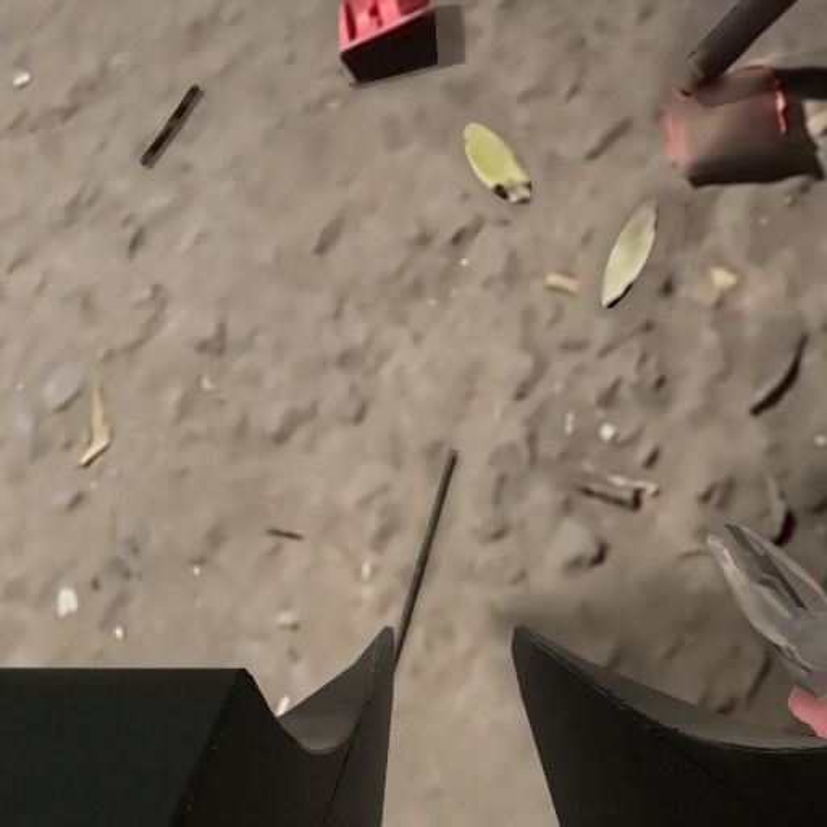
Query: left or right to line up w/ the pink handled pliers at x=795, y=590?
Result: Going by the photo, right.
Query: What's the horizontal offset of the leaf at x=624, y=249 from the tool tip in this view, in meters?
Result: From here, 0.097m right.
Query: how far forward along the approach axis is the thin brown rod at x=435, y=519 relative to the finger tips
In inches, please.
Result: The thin brown rod at x=435, y=519: 2.7in.
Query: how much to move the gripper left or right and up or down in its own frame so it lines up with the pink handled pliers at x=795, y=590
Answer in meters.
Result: Move 0.148m right and 0.025m down.
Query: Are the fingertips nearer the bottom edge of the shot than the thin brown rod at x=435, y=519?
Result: Yes.
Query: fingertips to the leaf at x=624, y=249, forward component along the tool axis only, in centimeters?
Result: About 13.3cm.
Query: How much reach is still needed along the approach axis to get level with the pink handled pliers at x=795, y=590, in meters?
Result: 0.033m.
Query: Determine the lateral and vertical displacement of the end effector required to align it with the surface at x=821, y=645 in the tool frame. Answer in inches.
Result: Go 6.1in right and 1.7in down.
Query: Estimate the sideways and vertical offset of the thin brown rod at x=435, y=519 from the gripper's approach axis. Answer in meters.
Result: Move the gripper 0.002m left and 0.017m down.
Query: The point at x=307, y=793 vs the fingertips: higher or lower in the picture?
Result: The point at x=307, y=793 is lower in the picture.
